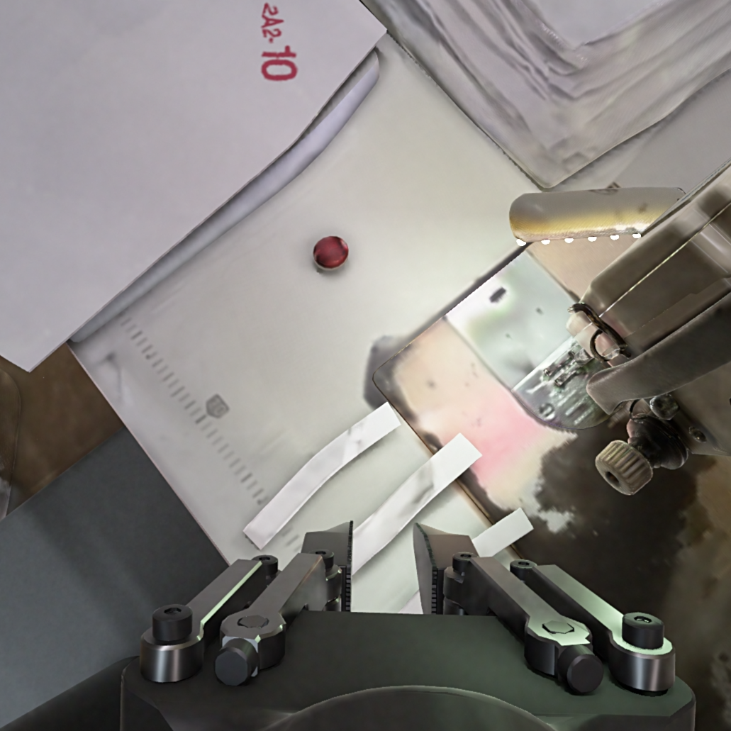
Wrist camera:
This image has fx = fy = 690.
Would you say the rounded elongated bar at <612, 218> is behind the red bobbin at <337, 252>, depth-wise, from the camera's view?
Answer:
no
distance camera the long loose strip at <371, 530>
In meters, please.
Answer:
0.354 m
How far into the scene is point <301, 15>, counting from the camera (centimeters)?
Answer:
40.5 cm
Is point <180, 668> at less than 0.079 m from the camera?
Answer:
no
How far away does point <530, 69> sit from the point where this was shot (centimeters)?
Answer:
37.7 cm
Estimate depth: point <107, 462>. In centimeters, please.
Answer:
84.5 cm
